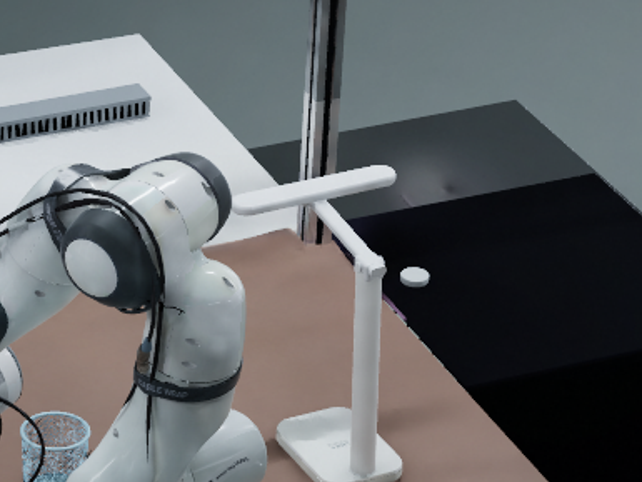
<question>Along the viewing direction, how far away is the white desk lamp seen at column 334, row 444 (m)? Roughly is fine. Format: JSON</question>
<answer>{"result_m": 4.5}</answer>
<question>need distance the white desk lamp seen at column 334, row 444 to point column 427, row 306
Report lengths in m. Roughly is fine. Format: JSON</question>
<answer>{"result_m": 0.5}</answer>
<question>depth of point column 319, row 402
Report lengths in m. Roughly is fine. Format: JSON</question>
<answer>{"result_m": 4.7}</answer>
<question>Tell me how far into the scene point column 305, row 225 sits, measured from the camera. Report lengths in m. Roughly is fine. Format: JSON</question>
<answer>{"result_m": 5.0}</answer>
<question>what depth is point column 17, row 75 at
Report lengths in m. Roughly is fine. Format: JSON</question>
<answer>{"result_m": 5.5}</answer>
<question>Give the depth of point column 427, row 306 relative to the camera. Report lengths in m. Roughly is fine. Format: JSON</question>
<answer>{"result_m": 5.0}</answer>
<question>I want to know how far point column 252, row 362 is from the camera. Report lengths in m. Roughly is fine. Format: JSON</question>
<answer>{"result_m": 4.7}</answer>
